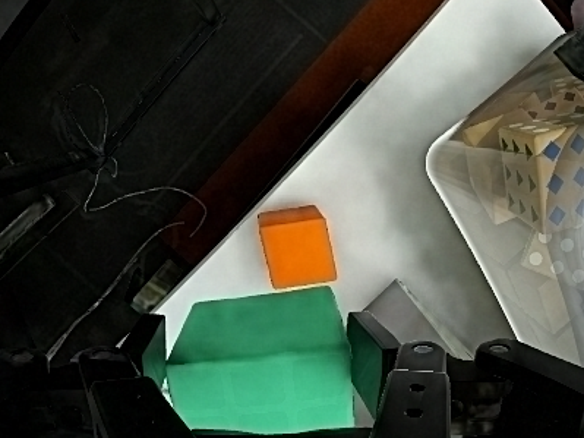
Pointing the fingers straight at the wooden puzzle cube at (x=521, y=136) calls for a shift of 5.9 inches to the right and 2.9 inches up.
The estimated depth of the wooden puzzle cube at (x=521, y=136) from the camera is 8.2 inches.
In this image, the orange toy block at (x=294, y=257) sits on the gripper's right.
